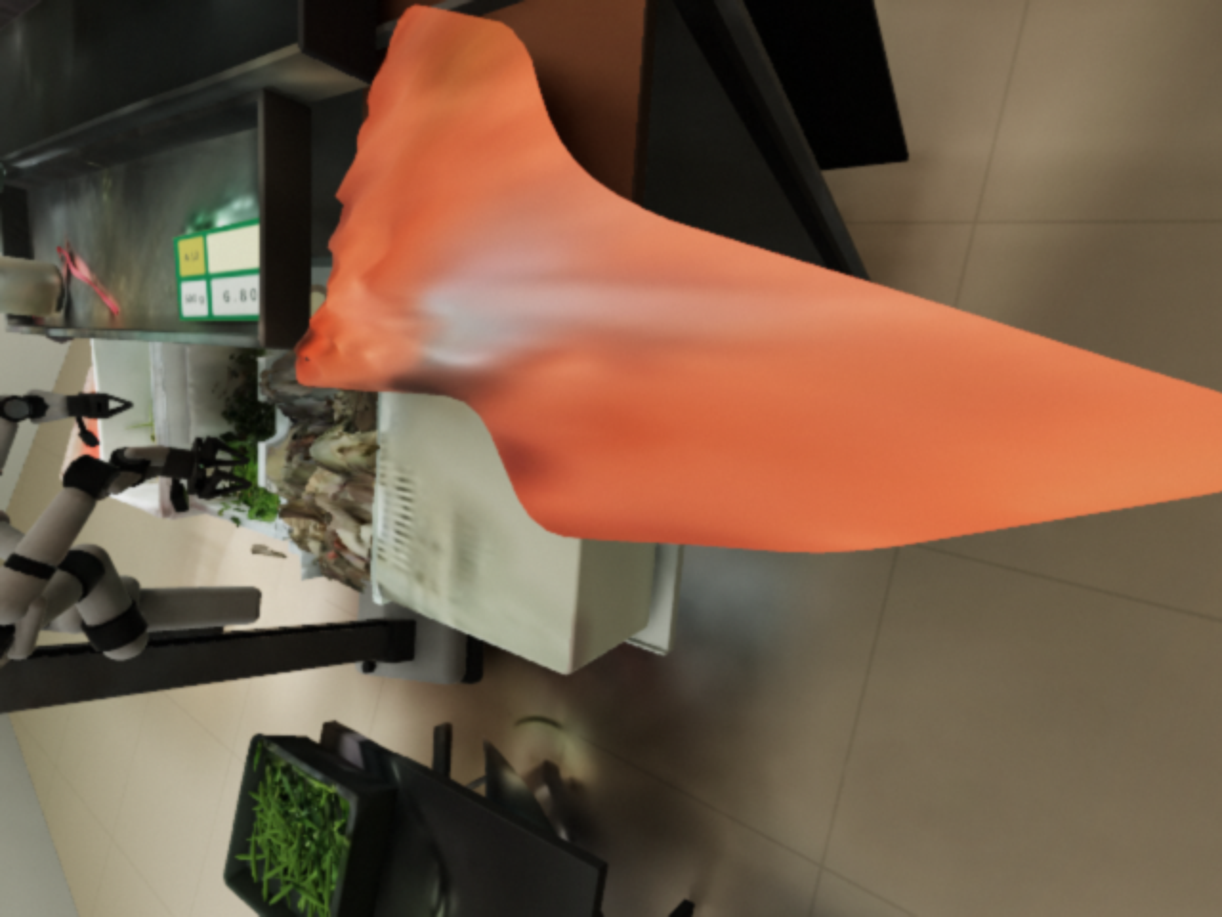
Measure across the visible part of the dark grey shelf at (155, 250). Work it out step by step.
Actual span ≈ 38.2 cm
Edges: (155, 122), (155, 341)
Span in pixels = 341 - 122 = 219 px
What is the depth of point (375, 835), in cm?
140.6
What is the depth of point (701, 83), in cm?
89.8
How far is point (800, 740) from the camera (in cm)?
159.6
